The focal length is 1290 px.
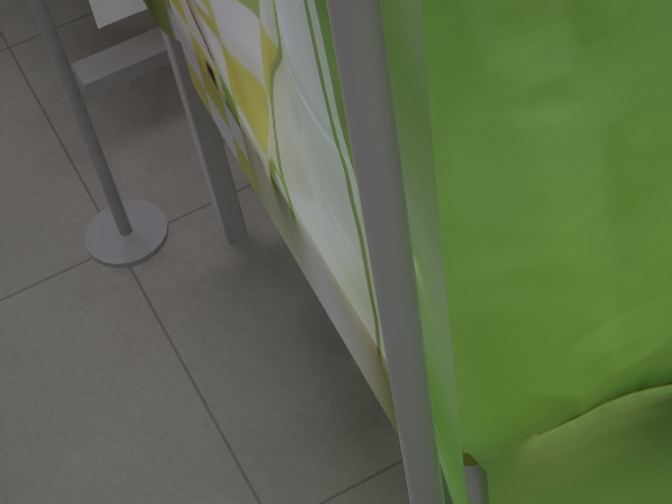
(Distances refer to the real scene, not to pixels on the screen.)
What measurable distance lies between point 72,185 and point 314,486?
29.62 inches

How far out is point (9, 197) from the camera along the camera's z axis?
2.226 metres

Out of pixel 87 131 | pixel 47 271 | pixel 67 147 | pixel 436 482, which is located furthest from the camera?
pixel 67 147

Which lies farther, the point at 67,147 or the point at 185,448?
the point at 67,147

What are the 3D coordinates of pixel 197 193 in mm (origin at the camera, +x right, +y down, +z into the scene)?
(-233, -98, 2175)

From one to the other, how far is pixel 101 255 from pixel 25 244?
0.147 metres

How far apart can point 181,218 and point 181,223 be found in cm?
1.2

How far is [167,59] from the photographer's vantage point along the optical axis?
2.389 meters

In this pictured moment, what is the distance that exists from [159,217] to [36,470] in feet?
1.587

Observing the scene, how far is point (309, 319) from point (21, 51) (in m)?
0.900

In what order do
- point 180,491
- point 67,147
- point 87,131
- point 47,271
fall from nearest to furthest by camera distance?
point 180,491 → point 87,131 → point 47,271 → point 67,147

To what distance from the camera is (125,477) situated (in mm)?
1832

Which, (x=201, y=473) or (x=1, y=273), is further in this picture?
(x=1, y=273)

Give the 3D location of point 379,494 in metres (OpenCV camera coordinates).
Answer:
(0.060, 0.331, 1.763)

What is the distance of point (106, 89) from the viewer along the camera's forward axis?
2.370m

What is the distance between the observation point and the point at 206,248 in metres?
2.092

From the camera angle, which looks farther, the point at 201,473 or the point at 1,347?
the point at 1,347

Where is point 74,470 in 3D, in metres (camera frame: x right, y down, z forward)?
(-0.376, 0.313, 1.850)

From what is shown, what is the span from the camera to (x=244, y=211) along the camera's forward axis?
84.01 inches

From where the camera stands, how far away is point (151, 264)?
208.5 cm

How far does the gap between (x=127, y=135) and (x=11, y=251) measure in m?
0.303

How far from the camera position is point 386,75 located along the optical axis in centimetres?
54.1

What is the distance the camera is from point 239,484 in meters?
1.801
